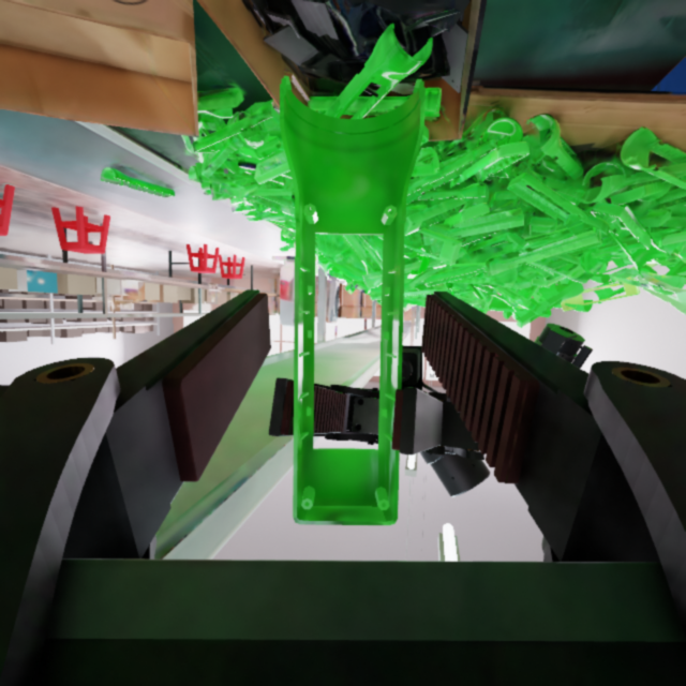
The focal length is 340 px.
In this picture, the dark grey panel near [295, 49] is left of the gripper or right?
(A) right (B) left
B
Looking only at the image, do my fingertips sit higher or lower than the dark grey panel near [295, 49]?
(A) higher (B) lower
B
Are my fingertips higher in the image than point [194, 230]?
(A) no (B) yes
A
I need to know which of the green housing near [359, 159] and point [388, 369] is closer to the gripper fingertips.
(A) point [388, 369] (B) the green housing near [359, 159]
A
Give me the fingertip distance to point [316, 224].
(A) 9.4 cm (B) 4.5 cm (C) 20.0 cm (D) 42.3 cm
B
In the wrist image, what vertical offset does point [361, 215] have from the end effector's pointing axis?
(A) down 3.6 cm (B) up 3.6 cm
B
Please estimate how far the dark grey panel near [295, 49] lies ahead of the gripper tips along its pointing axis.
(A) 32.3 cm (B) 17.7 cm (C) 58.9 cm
A
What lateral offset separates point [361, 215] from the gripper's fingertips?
right 0.6 cm
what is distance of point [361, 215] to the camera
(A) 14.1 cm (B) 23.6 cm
A
